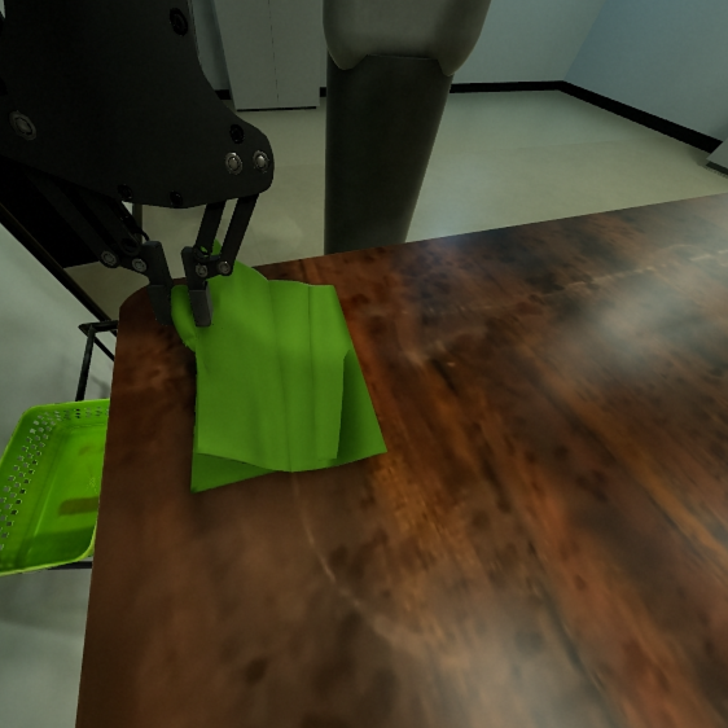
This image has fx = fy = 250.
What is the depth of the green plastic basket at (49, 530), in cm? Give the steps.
Actual size ≈ 26.7 cm
Opposite edges: (18, 572), (36, 405)
Apparent size = √((36 − 18)² + (572 − 405)²) = 168 px
Depth = focal length × actual size ÷ apparent size = 250 × 26.7 ÷ 168 = 39.7 cm
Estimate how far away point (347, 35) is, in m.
0.27
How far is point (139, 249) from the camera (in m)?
0.10
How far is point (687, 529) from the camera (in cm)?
15.4
